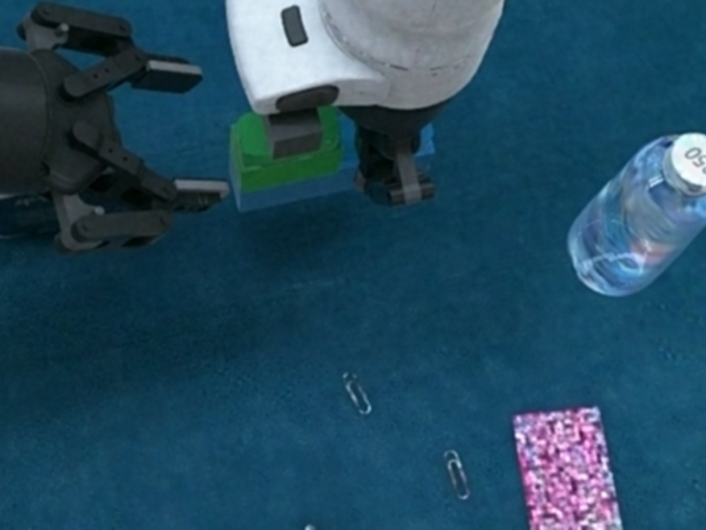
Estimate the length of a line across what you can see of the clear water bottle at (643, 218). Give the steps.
True size: about 6.1 cm
Edges: (607, 183), (680, 254)
Size in pixels = sqrt((680 - 607)^2 + (254 - 183)^2) = 102 px
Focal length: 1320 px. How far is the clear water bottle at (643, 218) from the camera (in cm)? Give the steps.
Depth = focal length * true size / size in pixels = 1320 * 6.1 / 102 = 78.9 cm
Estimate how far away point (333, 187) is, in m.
0.83
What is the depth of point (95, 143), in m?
0.68
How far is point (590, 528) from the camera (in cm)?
82.6
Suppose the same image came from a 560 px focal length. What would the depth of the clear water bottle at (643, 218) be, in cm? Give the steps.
Depth = focal length * true size / size in pixels = 560 * 6.1 / 102 = 33.5 cm
